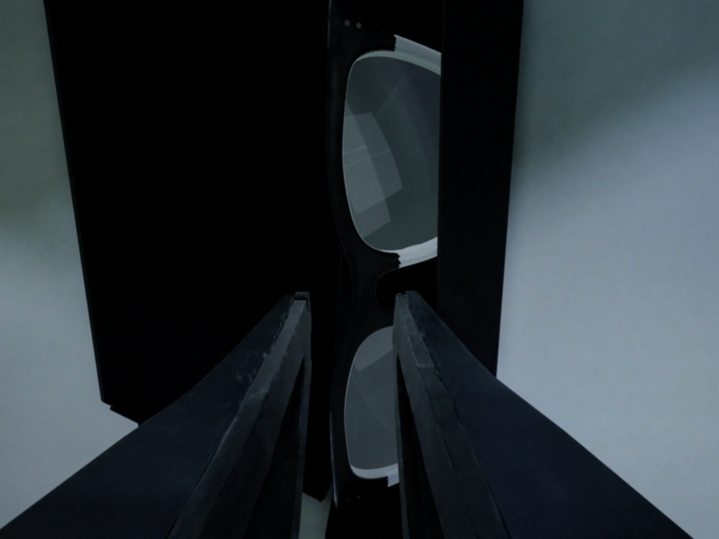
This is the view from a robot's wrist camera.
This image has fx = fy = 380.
1. Guess how far the point at (x=384, y=256) is from the lens. Use a full sentence.
The photo places the point at (x=384, y=256) at a depth of 9.9 cm.
2. Guess how far the point at (x=267, y=532) is from the lens. Use a full sentence.
From the viewpoint of this photo, the point at (x=267, y=532) is 6.4 cm away.
3. Is the point at (x=30, y=206) at a shallower depth than the point at (x=95, y=1)?
No.
